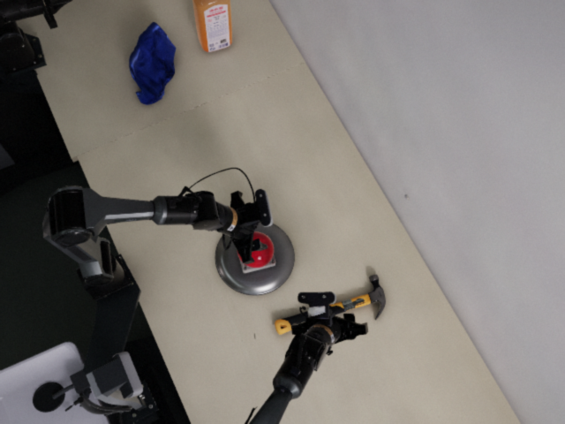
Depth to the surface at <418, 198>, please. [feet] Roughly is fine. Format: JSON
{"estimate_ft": 5}

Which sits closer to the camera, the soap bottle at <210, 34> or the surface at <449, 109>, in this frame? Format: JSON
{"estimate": "surface at <449, 109>"}

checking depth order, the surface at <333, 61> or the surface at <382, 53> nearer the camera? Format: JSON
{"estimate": "surface at <382, 53>"}

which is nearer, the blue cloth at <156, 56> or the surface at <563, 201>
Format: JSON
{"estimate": "surface at <563, 201>"}

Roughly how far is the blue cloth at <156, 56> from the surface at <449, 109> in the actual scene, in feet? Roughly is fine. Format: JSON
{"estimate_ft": 3}

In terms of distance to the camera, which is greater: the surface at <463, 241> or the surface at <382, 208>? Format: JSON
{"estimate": "surface at <382, 208>"}

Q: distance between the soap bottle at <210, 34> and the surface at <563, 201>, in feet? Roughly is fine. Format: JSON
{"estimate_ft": 4}

